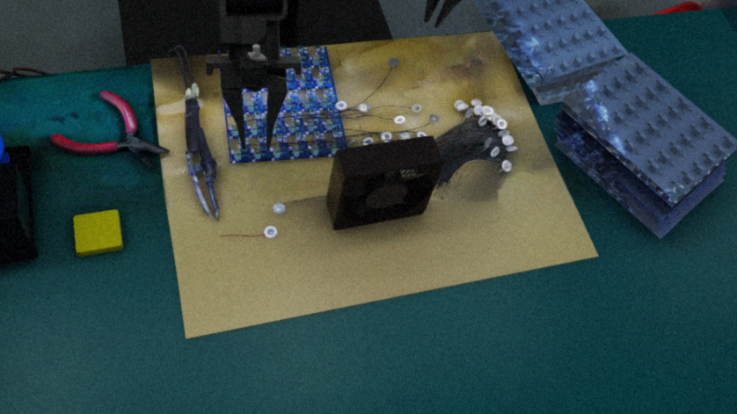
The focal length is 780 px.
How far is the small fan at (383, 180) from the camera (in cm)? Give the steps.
True span: about 13.8 cm
Edge pixels: (328, 191), (441, 170)
Apparent span = sqrt((441 - 328)^2 + (191 - 170)^2) = 115 px
Distance = focal length * true span / apparent span = 780 * 13.8 / 115 = 93.6 cm
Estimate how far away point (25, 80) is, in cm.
100.3
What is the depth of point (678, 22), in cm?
129.0
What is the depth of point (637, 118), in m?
1.02
